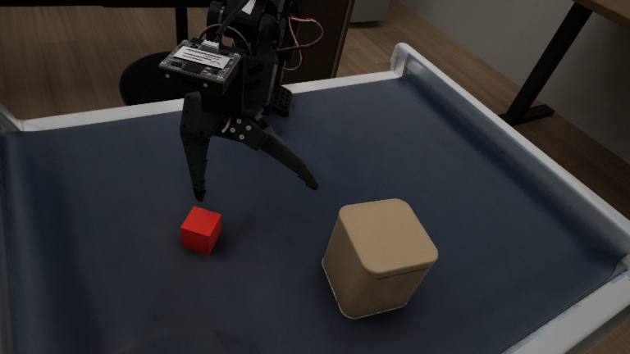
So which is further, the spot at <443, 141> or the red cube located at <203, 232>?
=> the spot at <443, 141>
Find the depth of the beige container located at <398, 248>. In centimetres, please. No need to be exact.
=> around 35 cm
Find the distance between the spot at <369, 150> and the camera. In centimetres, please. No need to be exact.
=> around 58 cm
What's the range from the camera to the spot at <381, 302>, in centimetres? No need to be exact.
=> around 38 cm
